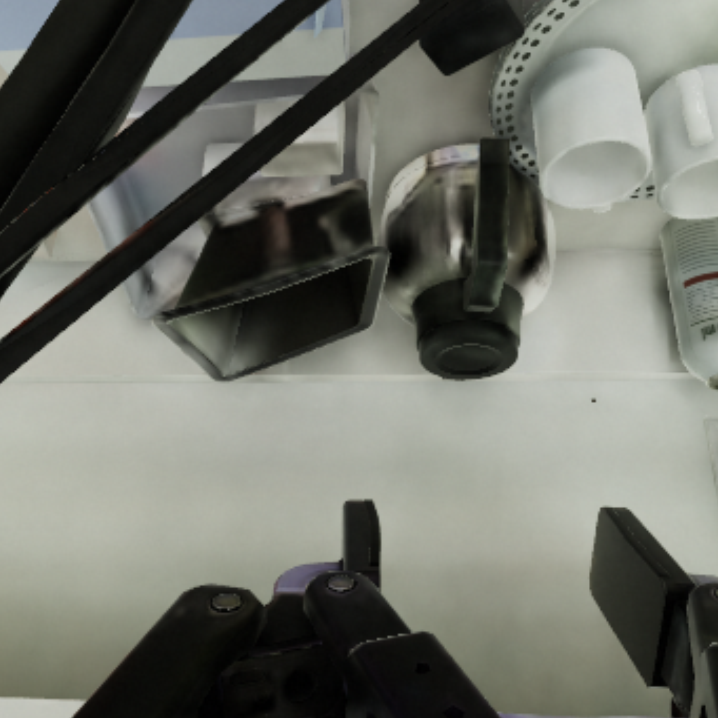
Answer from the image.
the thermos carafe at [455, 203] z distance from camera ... 62.3 cm
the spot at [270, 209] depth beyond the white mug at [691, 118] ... 12.7 cm
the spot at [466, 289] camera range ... 60.7 cm
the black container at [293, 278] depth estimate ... 57.3 cm
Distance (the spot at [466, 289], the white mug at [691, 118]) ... 20.0 cm
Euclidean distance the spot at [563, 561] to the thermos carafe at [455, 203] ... 34.4 cm
